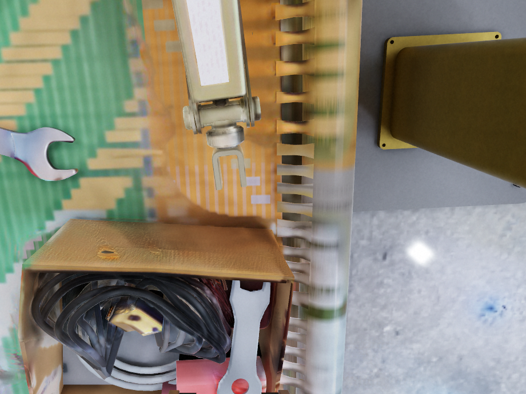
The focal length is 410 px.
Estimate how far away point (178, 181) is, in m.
0.350
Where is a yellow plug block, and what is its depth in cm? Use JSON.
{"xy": [123, 313], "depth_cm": 28.4}
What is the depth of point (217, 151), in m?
0.255
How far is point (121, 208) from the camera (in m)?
0.356
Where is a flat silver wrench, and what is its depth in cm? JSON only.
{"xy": [254, 302], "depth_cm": 29.8}
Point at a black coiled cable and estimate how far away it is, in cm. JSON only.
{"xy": [212, 336], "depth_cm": 29.2}
